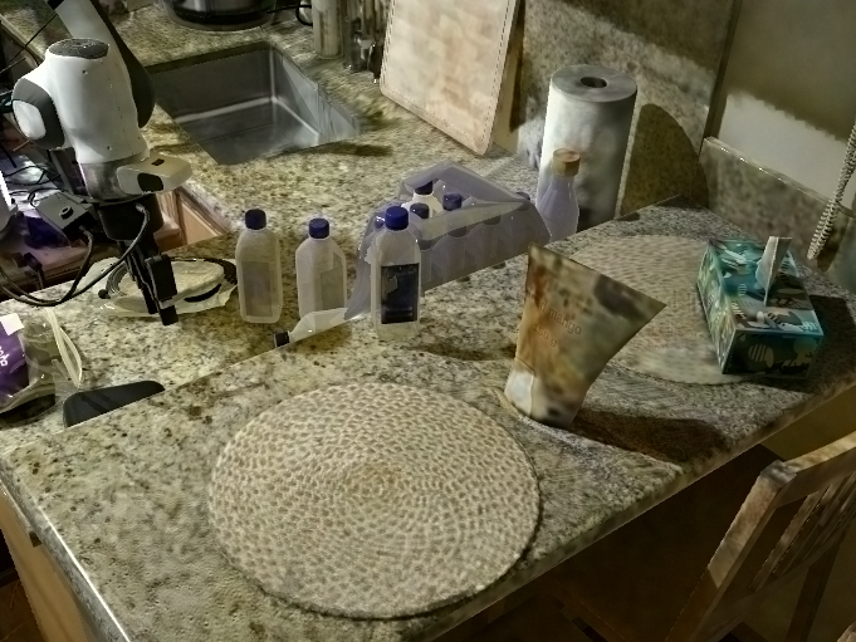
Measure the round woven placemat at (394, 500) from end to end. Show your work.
Physical size: about 38.0 cm
Opposite edges: (206, 500), (540, 500)
Size in pixels = 540 - 206 = 334 px
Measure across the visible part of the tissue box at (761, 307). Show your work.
Physical size: about 14.1 cm
Opposite edges: (707, 322), (808, 295)
Size in pixels = sqrt((808 - 707)^2 + (322 - 295)^2) = 105 px
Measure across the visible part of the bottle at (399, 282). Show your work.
Physical size: about 6.7 cm
Opposite edges: (371, 282), (421, 282)
Size in pixels = 421 - 371 = 50 px
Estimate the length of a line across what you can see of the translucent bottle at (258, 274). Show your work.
Physical size: about 6.5 cm
Opposite edges: (237, 275), (281, 273)
Size in pixels = sqrt((281 - 237)^2 + (275 - 273)^2) = 44 px
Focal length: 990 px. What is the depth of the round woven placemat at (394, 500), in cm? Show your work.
Depth = focal length * physical size / size in pixels = 990 * 38.0 / 334 = 112.6 cm
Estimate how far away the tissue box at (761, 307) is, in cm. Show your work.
Depth = focal length * physical size / size in pixels = 990 * 14.1 / 105 = 132.9 cm
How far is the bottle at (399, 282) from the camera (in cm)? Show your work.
Depth = focal length * physical size / size in pixels = 990 * 6.7 / 50 = 132.7 cm
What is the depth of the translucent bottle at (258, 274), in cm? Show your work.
Depth = focal length * physical size / size in pixels = 990 * 6.5 / 44 = 146.2 cm
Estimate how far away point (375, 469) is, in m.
1.17
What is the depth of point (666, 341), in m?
1.40
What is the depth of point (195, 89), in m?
2.33
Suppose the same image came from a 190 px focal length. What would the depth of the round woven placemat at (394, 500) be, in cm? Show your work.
Depth = focal length * physical size / size in pixels = 190 * 38.0 / 334 = 21.6 cm
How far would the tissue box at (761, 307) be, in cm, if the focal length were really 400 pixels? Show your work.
Depth = focal length * physical size / size in pixels = 400 * 14.1 / 105 = 53.7 cm
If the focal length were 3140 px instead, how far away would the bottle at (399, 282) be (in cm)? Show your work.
Depth = focal length * physical size / size in pixels = 3140 * 6.7 / 50 = 420.8 cm
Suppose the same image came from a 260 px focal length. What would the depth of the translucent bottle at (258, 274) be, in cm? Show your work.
Depth = focal length * physical size / size in pixels = 260 * 6.5 / 44 = 38.4 cm
